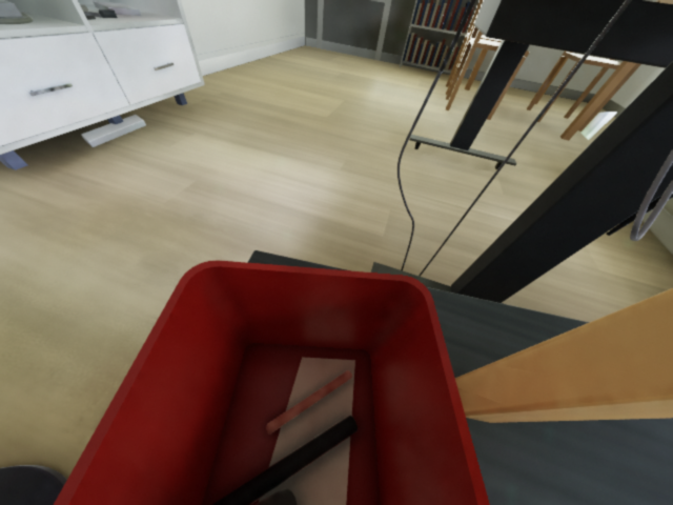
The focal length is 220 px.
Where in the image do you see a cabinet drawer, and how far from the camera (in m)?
(155, 47), 1.121 m

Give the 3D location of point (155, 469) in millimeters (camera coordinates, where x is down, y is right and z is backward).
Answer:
(91, -76, -93)

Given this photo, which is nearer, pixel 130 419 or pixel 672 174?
pixel 130 419

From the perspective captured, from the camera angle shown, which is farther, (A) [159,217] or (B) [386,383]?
(A) [159,217]

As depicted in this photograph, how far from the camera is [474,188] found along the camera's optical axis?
1.203 m

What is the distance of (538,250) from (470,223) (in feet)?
1.956

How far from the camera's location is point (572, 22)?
1.740 feet

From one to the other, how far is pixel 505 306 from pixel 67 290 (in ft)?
3.290

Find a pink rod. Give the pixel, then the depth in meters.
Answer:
[313,397], 0.156 meters

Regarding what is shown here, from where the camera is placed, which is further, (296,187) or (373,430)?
(296,187)

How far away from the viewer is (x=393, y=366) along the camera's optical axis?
0.467 ft

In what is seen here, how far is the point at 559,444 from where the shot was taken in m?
0.162

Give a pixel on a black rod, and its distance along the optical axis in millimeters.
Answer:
(250,490), 123 millimeters

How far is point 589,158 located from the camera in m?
0.347

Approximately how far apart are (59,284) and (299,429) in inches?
35.31

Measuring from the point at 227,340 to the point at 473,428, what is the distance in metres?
0.188

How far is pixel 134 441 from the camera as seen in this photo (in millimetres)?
84

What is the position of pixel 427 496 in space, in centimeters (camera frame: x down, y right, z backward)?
(10.3, 3.8, -9.5)

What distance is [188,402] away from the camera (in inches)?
4.46

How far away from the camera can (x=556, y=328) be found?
0.730ft
